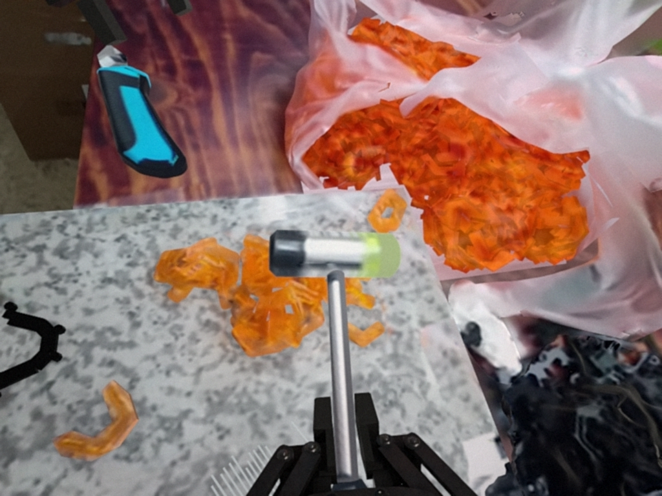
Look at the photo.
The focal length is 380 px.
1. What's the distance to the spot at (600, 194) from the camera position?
286 mm
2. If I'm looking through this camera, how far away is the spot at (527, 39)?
356 mm
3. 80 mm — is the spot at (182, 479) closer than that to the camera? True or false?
false
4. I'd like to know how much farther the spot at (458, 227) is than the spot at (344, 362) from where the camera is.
134 mm
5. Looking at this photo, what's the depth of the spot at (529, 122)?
278 mm
